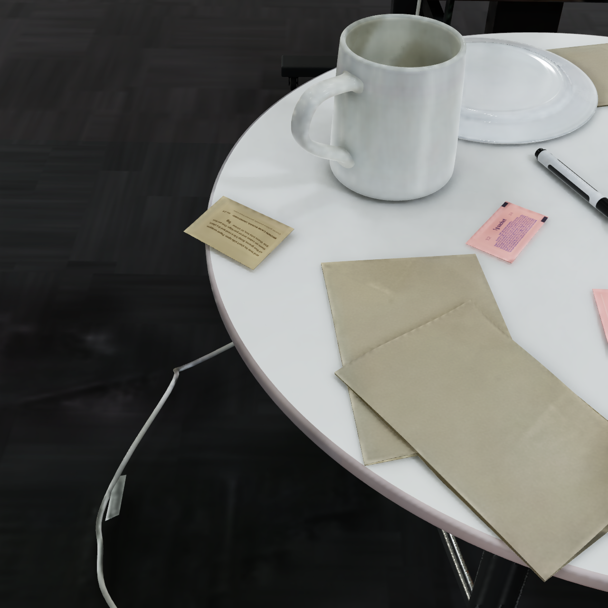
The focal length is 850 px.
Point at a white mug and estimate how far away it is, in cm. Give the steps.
Pixel: (407, 62)
Edges: (367, 196), (387, 14)
Apparent size = √((387 − 367)² + (196 − 14)²) = 183 px
Actual size ≈ 13.4 cm
Depth = focal length × actual size / apparent size = 850 × 13.4 / 183 = 62.2 cm
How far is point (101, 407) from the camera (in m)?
1.400
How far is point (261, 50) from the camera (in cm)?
233.1
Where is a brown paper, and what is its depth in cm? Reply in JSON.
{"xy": [481, 414], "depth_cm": 47.8}
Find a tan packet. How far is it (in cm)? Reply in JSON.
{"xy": [248, 243], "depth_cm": 58.5}
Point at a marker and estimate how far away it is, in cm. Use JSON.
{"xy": [567, 173], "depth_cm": 64.4}
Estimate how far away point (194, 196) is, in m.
1.831
